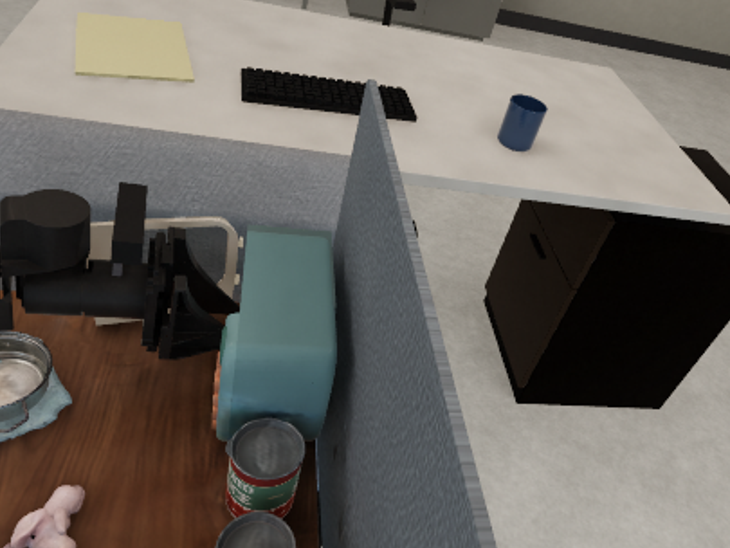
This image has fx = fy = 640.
How much distance separates the camera from the silver metal pot @ (4, 393)? Report lengths in centimeters. Number only.
65.4
Next, the distance between the pink toy @ (47, 536) and the point at (438, 420). Report lengths in centimeters. Number only.
38.0
How far off is the pink toy @ (47, 536) from whoever took this picture? Report lengths in centimeters. Number only.
54.5
